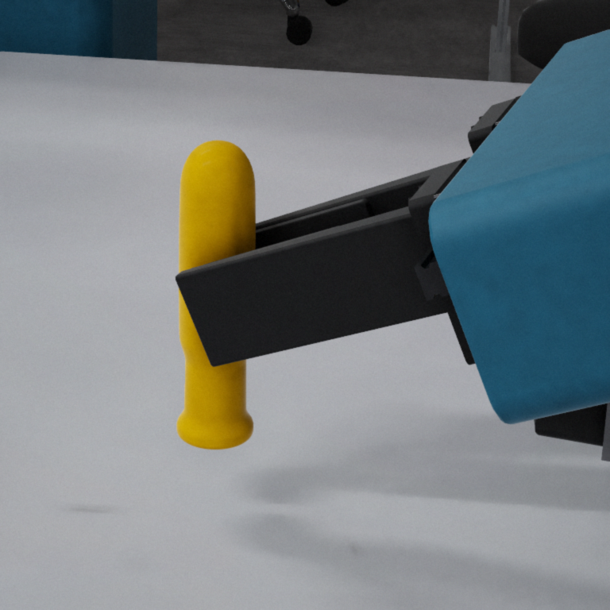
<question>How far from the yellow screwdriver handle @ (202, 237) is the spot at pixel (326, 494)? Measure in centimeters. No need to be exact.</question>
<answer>About 9 cm.</answer>
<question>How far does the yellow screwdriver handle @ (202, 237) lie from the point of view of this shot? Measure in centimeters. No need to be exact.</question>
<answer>About 42 cm.</answer>
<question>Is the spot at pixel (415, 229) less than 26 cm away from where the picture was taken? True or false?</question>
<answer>False.</answer>
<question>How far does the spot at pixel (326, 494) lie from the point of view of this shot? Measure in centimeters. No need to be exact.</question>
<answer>About 47 cm.</answer>
